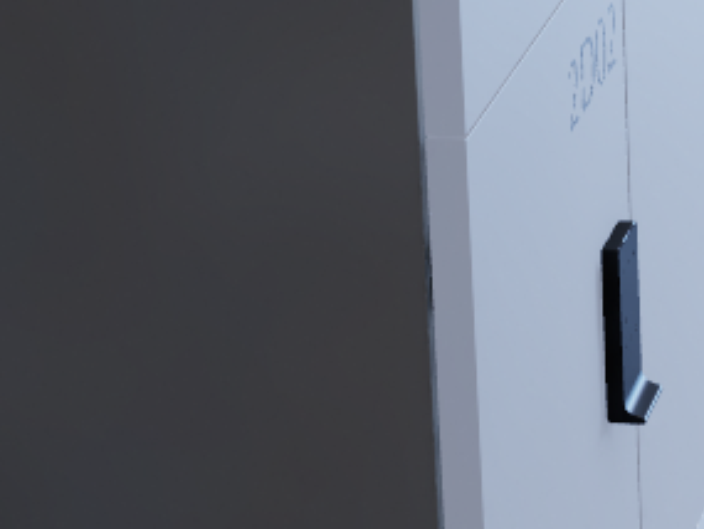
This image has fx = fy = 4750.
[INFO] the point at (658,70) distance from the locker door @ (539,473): 0.36 m.
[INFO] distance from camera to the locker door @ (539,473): 2.46 m.
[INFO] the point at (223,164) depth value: 2.30 m.
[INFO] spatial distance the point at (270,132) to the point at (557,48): 0.23 m.
